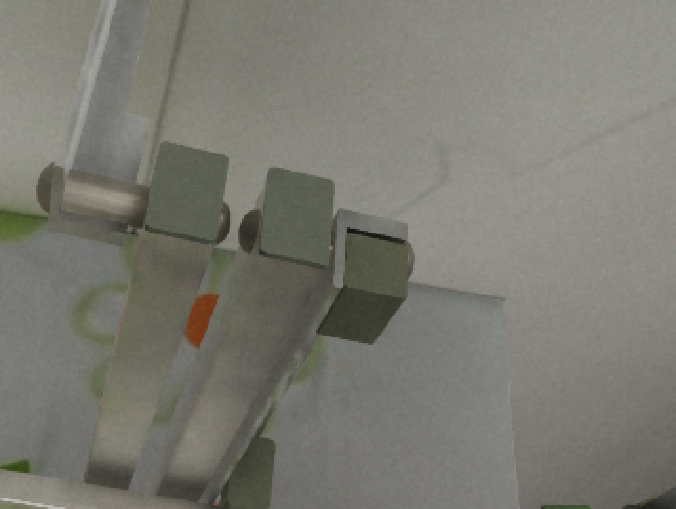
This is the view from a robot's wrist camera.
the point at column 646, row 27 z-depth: 55.3 centimeters.
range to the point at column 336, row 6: 53.6 centimeters.
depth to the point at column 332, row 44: 55.7 centimeters.
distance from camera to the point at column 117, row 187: 17.0 centimeters.
